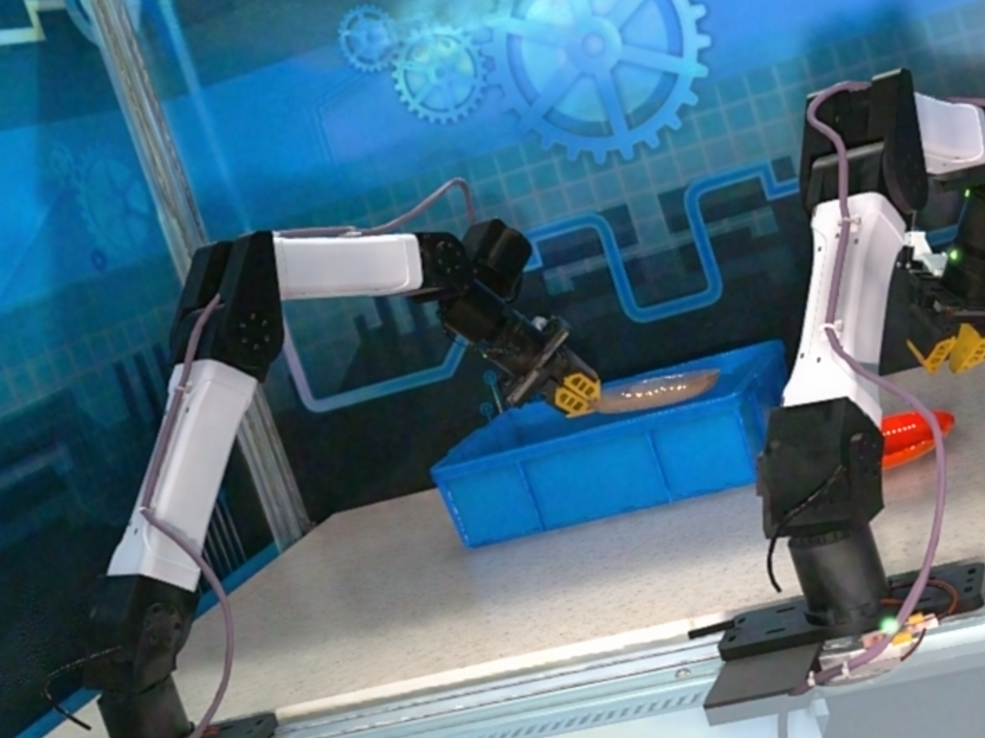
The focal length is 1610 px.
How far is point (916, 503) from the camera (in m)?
1.431
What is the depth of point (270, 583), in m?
1.892
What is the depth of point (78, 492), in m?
1.814
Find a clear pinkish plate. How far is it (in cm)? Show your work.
Location: (660, 392)
Edge pixels: (589, 405), (716, 380)
Apparent size = sqrt((716 - 589)**2 + (405 - 380)**2) = 129 px
Real size ~ 13.9 cm
Distance from the camera = focal length * real size / apparent size = 1610 * 13.9 / 129 = 173.5 cm
